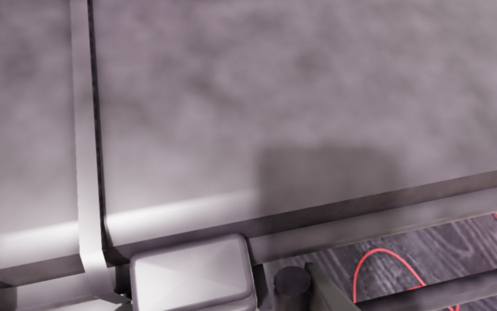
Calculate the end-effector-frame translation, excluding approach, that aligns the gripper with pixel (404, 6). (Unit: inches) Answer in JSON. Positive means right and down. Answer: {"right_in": 1.8, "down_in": -3.3}
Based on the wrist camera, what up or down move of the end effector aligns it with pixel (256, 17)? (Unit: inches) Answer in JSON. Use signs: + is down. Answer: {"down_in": -3.1}
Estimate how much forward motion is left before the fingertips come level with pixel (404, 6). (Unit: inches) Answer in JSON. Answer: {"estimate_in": 0.6}
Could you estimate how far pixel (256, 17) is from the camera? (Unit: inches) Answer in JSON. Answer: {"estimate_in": 3.2}
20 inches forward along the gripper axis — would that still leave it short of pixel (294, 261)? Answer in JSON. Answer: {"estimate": false}
